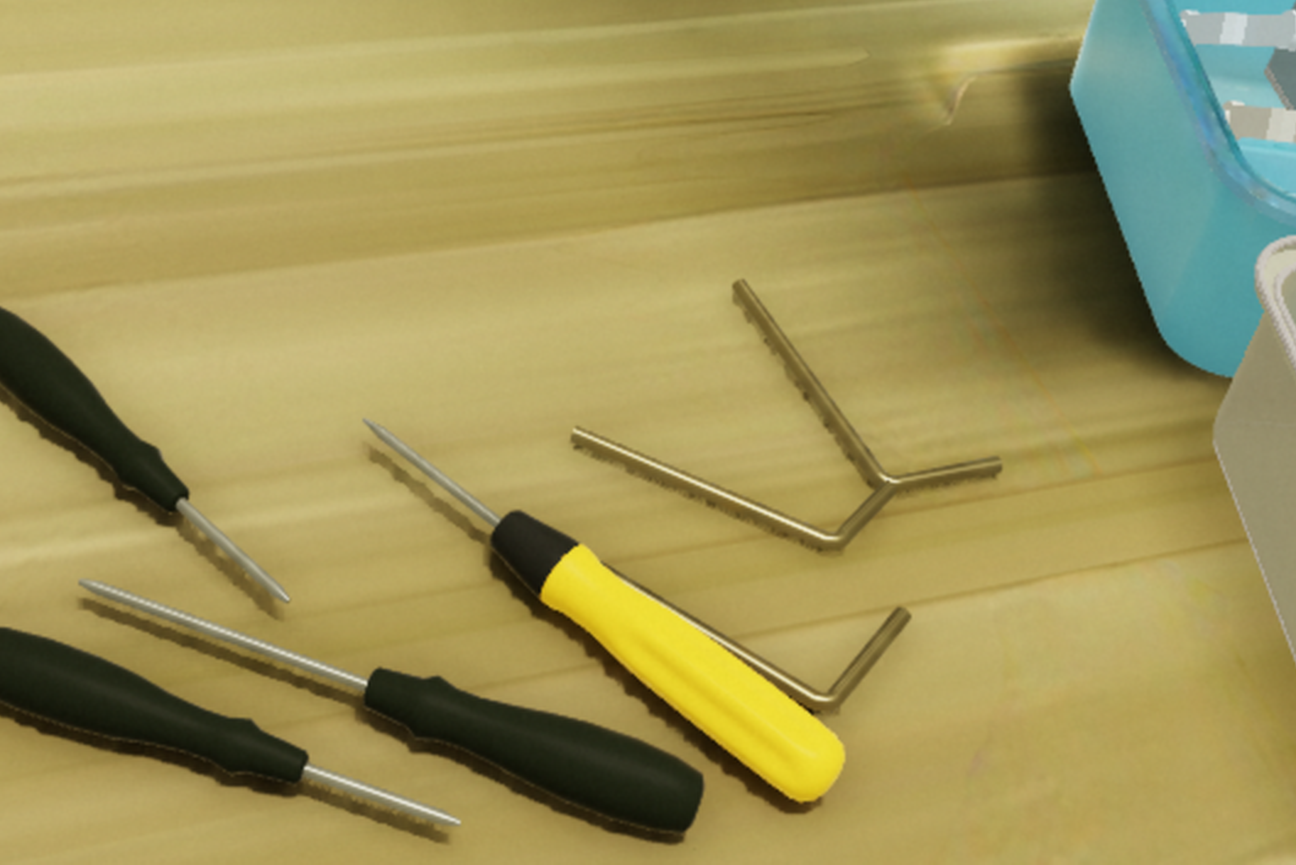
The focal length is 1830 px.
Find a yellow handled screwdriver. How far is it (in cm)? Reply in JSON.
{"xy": [630, 635], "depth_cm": 40.8}
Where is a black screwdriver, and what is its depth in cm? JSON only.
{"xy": [67, 393], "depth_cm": 43.1}
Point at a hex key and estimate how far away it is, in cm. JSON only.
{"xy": [581, 439], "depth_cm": 46.1}
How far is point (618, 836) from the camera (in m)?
0.387
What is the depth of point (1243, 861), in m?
0.408
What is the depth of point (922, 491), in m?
0.472
